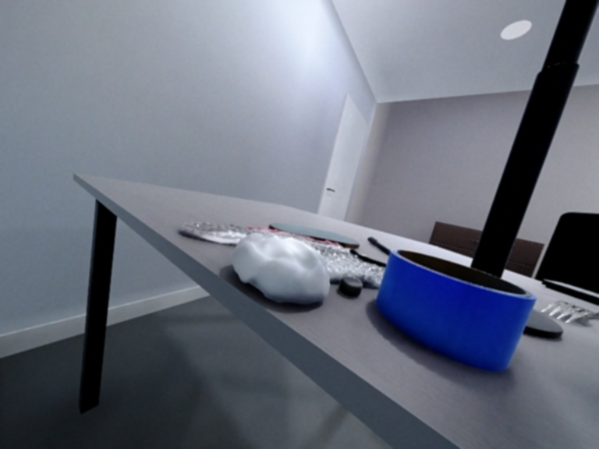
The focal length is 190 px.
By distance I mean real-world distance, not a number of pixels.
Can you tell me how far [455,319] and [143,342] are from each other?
4.061ft

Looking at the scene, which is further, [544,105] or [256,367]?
[256,367]

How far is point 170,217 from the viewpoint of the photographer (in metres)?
0.275

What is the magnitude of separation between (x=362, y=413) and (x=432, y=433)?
0.083 feet

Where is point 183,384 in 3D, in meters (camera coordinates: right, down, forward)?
(-0.454, 0.628, 0.762)

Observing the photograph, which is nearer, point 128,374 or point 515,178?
point 515,178

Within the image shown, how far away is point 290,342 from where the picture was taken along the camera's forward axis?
104 millimetres

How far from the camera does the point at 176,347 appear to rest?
0.916 meters

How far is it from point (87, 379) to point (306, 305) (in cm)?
91.3

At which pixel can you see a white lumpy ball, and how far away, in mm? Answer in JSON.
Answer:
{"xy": [295, 278], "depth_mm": 118}

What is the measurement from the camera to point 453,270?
0.165 meters

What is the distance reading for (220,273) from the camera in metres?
0.145

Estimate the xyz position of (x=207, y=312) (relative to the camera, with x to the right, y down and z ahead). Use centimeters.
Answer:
(-57.0, 54.1, 120.0)

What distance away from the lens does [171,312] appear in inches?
44.31

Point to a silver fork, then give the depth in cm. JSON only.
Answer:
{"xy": [575, 309], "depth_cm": 22.4}

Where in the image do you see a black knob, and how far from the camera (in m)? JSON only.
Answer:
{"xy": [356, 284], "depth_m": 0.156}

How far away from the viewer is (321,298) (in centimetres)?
13.0

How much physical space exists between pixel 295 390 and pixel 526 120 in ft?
3.514

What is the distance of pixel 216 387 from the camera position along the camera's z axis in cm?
78.1

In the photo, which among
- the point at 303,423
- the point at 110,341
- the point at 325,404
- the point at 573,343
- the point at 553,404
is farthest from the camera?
the point at 110,341
